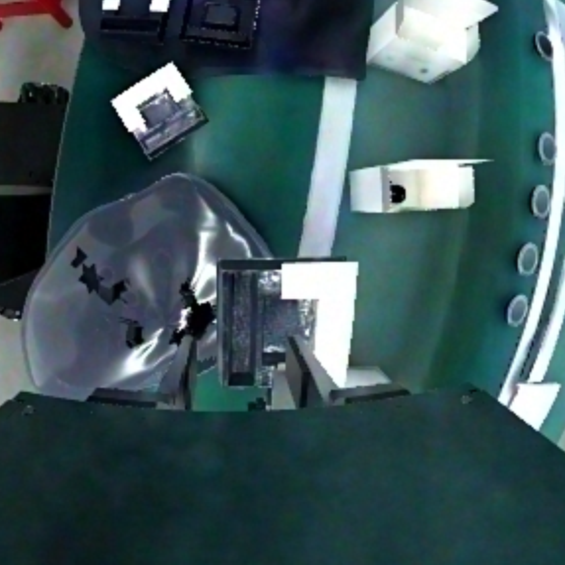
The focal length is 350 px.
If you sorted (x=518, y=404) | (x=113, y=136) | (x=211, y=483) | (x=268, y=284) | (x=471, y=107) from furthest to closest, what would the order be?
(x=518, y=404) → (x=471, y=107) → (x=113, y=136) → (x=268, y=284) → (x=211, y=483)

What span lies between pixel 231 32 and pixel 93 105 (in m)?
0.197

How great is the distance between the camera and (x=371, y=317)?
48.0cm

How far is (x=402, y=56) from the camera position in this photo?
349 mm

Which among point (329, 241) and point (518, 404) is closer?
point (329, 241)

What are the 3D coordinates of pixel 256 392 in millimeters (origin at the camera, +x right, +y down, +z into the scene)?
(-32, 156, 483)

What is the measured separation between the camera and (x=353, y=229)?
44.5 cm

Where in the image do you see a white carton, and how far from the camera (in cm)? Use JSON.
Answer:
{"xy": [416, 36], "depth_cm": 36.4}

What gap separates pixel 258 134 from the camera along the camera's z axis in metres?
0.397

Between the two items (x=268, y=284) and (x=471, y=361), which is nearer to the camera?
(x=268, y=284)

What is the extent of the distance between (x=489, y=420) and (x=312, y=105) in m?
0.404

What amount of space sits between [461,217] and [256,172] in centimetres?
30.4

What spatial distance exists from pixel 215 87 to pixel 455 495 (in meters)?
0.436

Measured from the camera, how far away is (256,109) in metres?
0.388

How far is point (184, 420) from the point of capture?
0.090 meters

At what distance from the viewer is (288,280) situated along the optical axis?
0.692 feet

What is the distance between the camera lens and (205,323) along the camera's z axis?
38.6 cm

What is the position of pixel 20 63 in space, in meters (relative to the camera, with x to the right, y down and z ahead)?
(-0.865, -0.709, 0.771)
